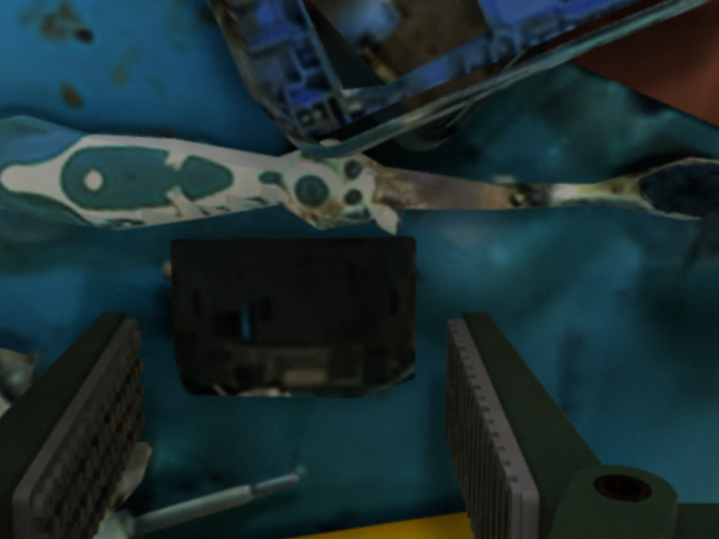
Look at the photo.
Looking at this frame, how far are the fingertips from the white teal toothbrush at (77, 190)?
5.2 cm.
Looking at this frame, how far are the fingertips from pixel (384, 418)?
2.8 cm.
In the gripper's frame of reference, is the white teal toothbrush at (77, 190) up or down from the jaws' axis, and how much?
Up 3.3 cm.
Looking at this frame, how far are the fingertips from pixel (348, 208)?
3.2 cm.
